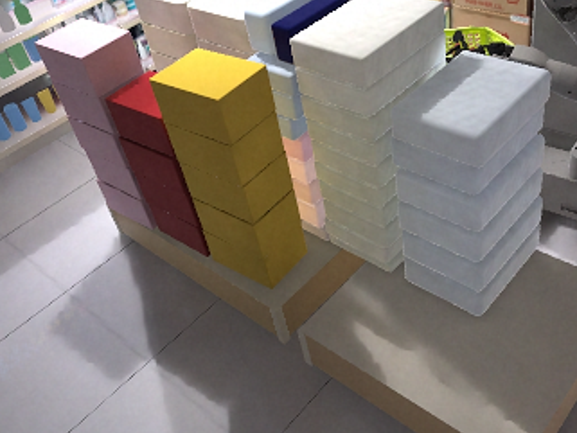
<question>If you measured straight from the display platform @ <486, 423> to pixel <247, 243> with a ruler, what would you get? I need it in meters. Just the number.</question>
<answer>0.94</answer>
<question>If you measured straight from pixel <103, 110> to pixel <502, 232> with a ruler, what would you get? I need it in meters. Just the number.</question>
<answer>1.43</answer>
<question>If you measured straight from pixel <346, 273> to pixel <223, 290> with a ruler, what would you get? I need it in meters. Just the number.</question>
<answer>0.47</answer>
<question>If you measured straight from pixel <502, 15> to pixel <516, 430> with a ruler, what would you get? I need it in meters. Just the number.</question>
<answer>1.90</answer>
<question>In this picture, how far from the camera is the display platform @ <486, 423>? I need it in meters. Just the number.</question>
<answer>1.79</answer>
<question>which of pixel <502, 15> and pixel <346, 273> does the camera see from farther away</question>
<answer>pixel <502, 15></answer>
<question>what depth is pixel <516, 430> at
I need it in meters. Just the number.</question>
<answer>1.75</answer>
